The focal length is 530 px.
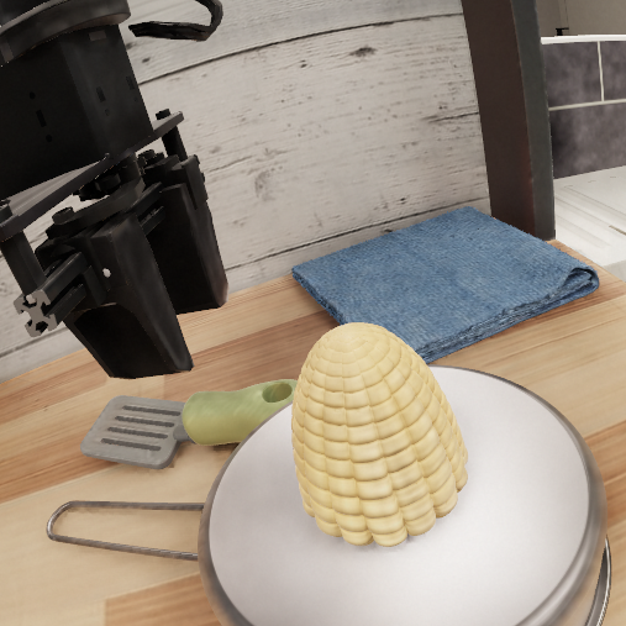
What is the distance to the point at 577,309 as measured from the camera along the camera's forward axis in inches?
7.75

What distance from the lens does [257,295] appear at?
27.3 centimetres

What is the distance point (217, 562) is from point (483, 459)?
6.1 centimetres

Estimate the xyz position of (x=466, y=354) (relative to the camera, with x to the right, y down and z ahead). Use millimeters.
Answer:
(56, 15, 189)

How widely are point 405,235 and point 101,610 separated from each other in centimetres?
22.4

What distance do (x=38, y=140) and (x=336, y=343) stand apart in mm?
99

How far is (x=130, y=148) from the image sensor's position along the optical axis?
0.446ft

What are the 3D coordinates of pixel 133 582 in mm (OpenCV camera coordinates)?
(-53, 76, 135)

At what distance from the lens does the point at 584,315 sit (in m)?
0.19

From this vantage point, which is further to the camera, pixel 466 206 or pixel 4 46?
pixel 466 206

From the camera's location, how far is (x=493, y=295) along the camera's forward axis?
0.21 meters

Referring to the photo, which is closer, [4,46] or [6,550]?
[4,46]

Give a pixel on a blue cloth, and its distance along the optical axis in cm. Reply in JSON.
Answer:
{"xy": [446, 303], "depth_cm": 20.9}

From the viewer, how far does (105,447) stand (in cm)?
17.9

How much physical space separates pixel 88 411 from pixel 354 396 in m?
0.17

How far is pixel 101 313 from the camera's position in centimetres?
14.2

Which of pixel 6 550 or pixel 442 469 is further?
pixel 6 550

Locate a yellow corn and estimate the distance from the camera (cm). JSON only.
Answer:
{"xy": [351, 438], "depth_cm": 8.6}

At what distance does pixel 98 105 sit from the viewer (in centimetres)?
12.2
